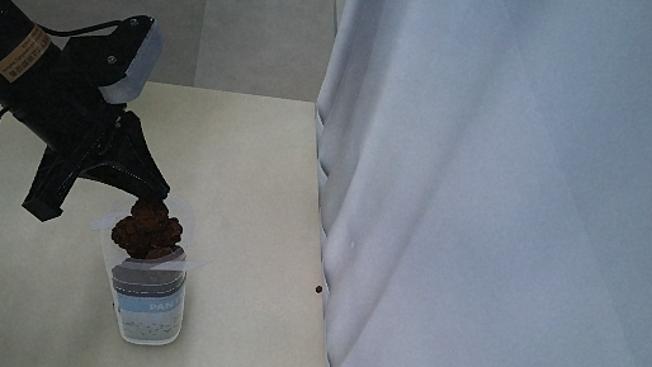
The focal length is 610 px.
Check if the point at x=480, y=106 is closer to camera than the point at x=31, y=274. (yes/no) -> Yes.
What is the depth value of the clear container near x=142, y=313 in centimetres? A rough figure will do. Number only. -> 57
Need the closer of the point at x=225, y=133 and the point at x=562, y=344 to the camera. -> point at x=562, y=344
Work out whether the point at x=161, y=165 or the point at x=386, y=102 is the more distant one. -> point at x=161, y=165
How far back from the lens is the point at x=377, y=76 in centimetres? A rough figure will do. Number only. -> 59
